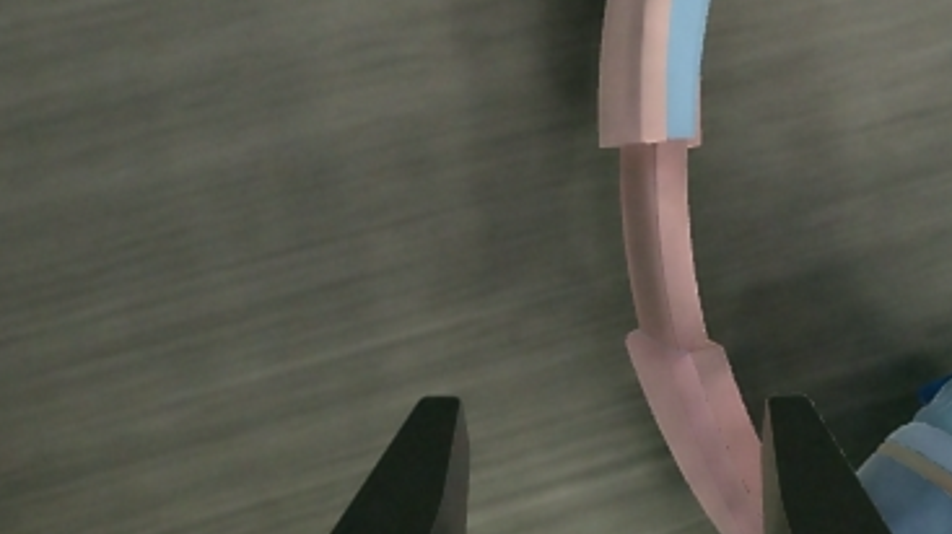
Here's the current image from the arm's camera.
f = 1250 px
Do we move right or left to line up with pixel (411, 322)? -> Left.
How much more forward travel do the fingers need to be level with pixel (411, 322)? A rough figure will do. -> 4 cm.
